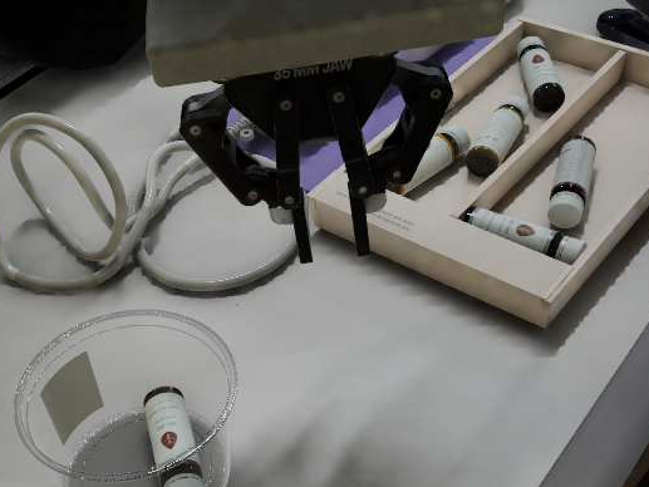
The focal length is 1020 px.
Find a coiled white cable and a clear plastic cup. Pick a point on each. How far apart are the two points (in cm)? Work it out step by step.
Coiled white cable: pixel (118, 227), depth ≈ 68.0 cm
Clear plastic cup: pixel (152, 349), depth ≈ 58.7 cm
Offset in the image plane ≈ 8.3 cm
Depth offset = 68.0 − 58.7 = 9.3 cm
Distance = √(offset in the image plane² + depth offset²) = √(8.3² + 9.3²) = 12.5 cm
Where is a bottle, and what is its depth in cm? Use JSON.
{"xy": [551, 97], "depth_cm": 78.0}
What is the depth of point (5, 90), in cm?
110.3
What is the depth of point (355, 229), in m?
0.542
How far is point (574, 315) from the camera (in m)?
0.642
